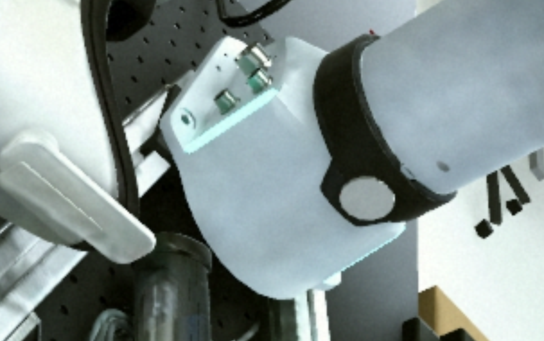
Pick the nearer of the spot at column 325, row 268 and the spot at column 467, row 27. Tell me briefly.
Answer: The closer one is the spot at column 467, row 27.
Identify the one closer to the camera: the spot at column 114, row 20 or the spot at column 92, row 192. Tell me briefly.
Answer: The spot at column 92, row 192 is closer to the camera.
How far are the spot at column 302, row 180 and the spot at column 114, row 20 from each other in mm? Tell me briefly.
Answer: Just about 152 millimetres.
Give me the range from the camera to the spot at column 322, row 275. I need it in mm. Tell me briefly.
Answer: 729 millimetres from the camera.
Relative to the spot at column 519, row 13, how far back does the spot at column 302, row 180 sit in mm? Tell me briefly.
Answer: Depth difference is 91 millimetres.
